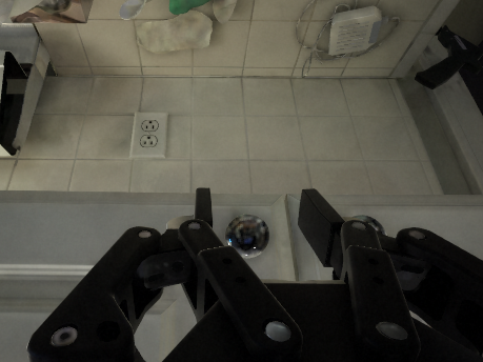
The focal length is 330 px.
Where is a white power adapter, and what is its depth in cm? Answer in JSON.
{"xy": [359, 33], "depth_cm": 60.6}
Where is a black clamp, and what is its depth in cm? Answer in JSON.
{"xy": [467, 58], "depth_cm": 63.0}
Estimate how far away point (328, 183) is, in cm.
60.7
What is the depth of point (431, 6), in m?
0.597
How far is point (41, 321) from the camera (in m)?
0.202
